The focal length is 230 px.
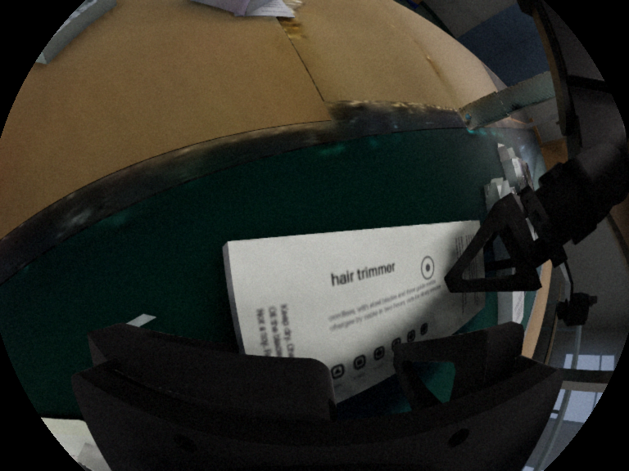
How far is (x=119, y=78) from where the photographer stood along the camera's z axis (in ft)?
0.309

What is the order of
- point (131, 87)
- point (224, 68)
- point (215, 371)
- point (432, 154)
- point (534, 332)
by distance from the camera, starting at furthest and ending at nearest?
1. point (534, 332)
2. point (432, 154)
3. point (224, 68)
4. point (131, 87)
5. point (215, 371)

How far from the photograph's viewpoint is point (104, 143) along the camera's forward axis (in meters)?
0.092

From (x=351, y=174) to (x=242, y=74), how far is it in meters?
0.120

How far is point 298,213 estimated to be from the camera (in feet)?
0.496

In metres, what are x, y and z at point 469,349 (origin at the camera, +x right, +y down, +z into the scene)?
(0.050, 0.037, 0.054)

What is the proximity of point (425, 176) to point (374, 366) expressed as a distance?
0.197m

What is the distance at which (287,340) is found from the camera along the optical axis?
10.4cm

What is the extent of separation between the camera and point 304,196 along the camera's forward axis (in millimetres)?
154

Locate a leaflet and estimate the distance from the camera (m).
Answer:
[281, 6], 0.163 m

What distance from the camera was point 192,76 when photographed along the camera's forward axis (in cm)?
12.1

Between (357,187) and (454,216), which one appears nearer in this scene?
(357,187)

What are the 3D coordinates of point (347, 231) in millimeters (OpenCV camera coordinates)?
(19, -2, 127)

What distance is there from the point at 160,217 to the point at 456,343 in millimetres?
156

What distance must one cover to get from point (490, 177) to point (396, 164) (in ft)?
0.992

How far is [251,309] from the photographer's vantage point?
3.87 inches

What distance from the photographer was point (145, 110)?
10.6 cm

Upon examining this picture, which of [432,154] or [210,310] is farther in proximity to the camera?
[432,154]
